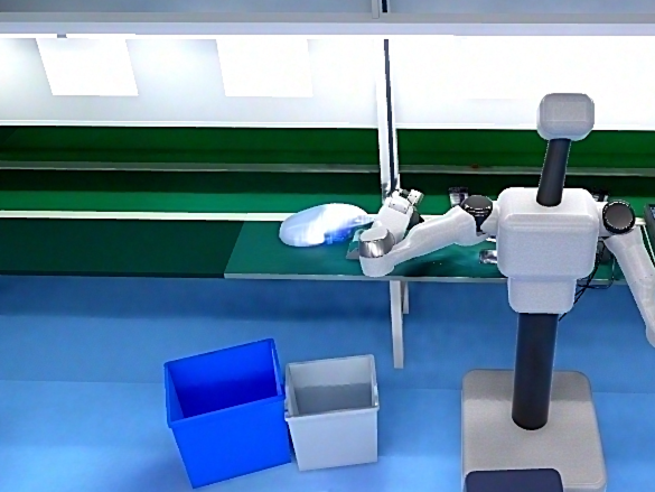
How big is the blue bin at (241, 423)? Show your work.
Real span ~ 46.0 cm
Edge pixels: (213, 352), (242, 474)
Span in the image = sqrt((242 - 213)**2 + (474 - 352)**2) = 125 px
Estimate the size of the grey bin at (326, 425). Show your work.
Real span ~ 39.3 cm
Edge pixels: (326, 359), (337, 466)
Span in the image = sqrt((337 - 326)**2 + (466 - 359)**2) = 108 px
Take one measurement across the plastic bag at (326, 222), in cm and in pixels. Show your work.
Real span ~ 14.8 cm
Edge pixels: (324, 205), (329, 244)
Span in the image = sqrt((329 - 324)**2 + (244 - 205)**2) = 39 px
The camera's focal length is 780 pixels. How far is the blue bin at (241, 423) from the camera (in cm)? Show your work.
Depth = focal length * real span / span in the image = 780 * 46.0 / 125 = 287.0 cm
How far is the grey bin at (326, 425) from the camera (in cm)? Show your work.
Depth = focal length * real span / span in the image = 780 * 39.3 / 108 = 283.8 cm
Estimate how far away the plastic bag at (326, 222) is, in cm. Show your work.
Depth = focal length * real span / span in the image = 780 * 14.8 / 39 = 296.0 cm
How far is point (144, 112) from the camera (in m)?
2.711
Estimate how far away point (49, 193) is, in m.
3.107
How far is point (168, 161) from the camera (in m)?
3.286
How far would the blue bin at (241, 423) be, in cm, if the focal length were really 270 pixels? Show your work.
Depth = focal length * real span / span in the image = 270 * 46.0 / 125 = 99.4 cm
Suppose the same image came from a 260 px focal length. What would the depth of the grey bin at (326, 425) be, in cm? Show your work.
Depth = focal length * real span / span in the image = 260 * 39.3 / 108 = 94.6 cm
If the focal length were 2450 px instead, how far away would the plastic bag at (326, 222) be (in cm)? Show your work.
Depth = focal length * real span / span in the image = 2450 * 14.8 / 39 = 929.7 cm
